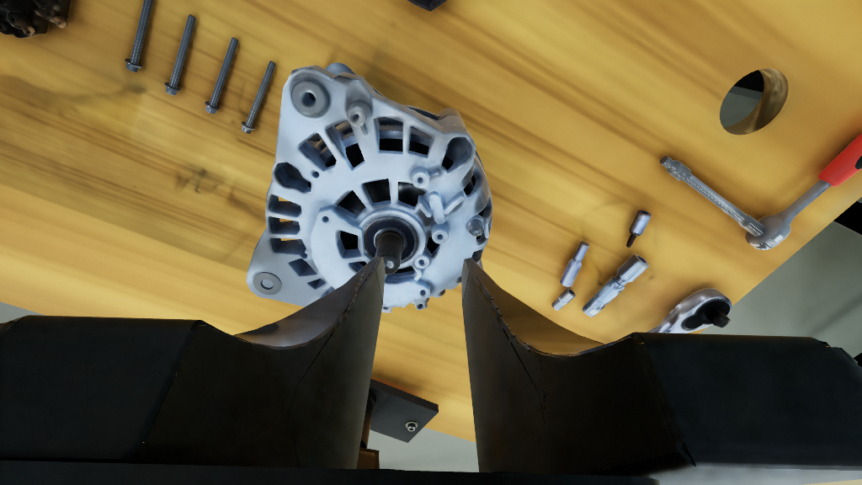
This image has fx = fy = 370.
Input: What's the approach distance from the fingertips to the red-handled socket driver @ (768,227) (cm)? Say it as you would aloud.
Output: fourteen centimetres
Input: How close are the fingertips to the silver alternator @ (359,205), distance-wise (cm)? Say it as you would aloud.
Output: eleven centimetres
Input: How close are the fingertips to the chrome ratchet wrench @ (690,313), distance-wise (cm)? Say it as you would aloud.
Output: thirty-seven centimetres
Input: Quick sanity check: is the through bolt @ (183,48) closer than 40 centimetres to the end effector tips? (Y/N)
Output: Y
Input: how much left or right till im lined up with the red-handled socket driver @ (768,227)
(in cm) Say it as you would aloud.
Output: thirty-one centimetres to the right
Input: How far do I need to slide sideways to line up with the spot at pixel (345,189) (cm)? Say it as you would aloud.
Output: five centimetres to the left
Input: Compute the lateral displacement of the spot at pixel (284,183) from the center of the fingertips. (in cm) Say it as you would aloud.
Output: eight centimetres to the left
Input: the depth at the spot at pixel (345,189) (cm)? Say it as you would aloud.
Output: twenty-two centimetres
